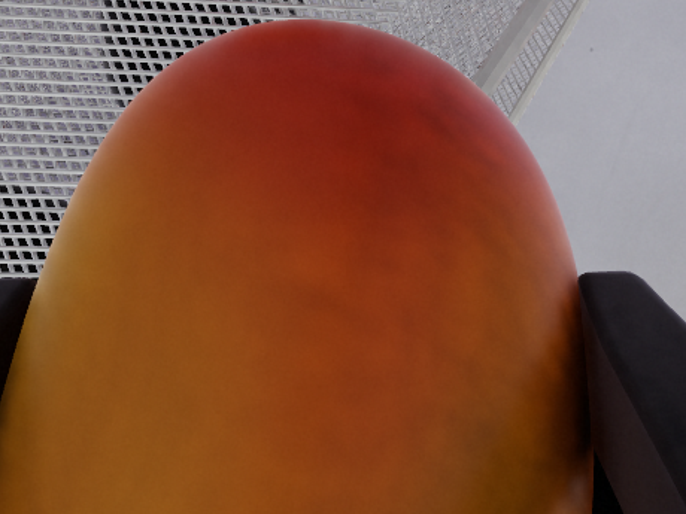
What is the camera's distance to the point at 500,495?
0.212 feet

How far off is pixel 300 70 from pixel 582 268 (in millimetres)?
415

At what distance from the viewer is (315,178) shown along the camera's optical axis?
74 mm

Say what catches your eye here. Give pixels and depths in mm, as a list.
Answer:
- white mesh rack [485, 78]: 148 mm

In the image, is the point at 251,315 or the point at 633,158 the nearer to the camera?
the point at 251,315

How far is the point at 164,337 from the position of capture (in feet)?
0.218

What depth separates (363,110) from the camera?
80 mm

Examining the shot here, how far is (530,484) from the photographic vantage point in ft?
0.220

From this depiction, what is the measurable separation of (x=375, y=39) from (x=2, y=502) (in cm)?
4.8

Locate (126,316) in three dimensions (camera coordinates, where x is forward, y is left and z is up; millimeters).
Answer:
(69, 14, -4)

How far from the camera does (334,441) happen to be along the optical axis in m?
0.061

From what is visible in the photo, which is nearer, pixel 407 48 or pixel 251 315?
pixel 251 315

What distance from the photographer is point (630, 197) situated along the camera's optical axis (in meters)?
0.484

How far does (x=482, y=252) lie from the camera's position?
7.4 cm

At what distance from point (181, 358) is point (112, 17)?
0.925 feet

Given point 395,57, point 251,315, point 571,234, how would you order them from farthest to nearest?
point 571,234 > point 395,57 > point 251,315

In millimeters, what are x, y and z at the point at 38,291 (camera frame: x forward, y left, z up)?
(80, 23, -3)

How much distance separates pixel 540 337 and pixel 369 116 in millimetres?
21
